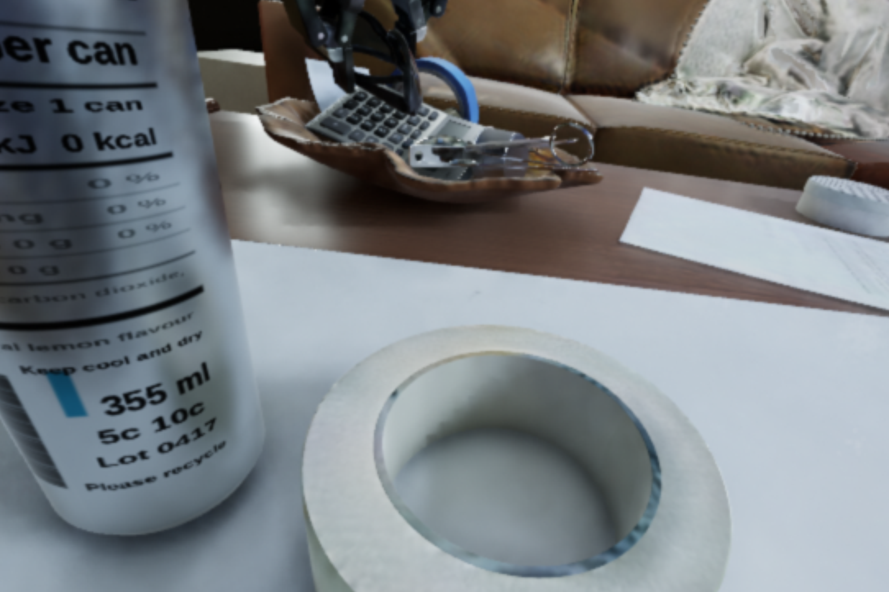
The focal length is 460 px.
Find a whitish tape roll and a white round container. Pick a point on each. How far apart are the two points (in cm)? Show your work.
Whitish tape roll: pixel (389, 584), depth: about 9.2 cm
White round container: pixel (871, 225), depth: about 50.1 cm
Offset across the image: about 46.8 cm
Depth offset = 50.1 - 9.2 = 40.9 cm
Straight-line distance = sqrt(offset across the image^2 + depth offset^2) = sqrt(46.8^2 + 40.9^2) = 62.2 cm
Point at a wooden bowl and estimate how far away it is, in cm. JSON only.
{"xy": [345, 159], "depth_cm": 35.2}
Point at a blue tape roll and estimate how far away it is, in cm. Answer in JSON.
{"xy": [468, 100], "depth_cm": 43.6}
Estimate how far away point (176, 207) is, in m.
0.095
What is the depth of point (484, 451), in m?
0.172
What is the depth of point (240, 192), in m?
0.373
